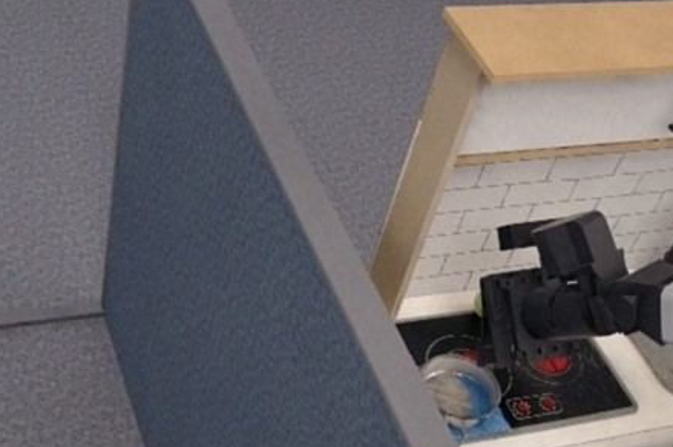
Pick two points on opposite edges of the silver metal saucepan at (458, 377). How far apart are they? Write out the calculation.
Actual span: about 9.6 cm
Opposite edges: (445, 353), (482, 422)
Apparent span = sqrt((482 - 445)^2 + (422 - 353)^2) = 78 px
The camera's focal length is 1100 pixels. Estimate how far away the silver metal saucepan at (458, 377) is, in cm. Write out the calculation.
Depth = focal length * actual span / apparent span = 1100 * 9.6 / 78 = 135.4 cm
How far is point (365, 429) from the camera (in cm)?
105.0
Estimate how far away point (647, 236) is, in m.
1.500
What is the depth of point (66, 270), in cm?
223.5
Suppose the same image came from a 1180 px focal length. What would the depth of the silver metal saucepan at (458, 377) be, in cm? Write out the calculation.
Depth = focal length * actual span / apparent span = 1180 * 9.6 / 78 = 145.2 cm
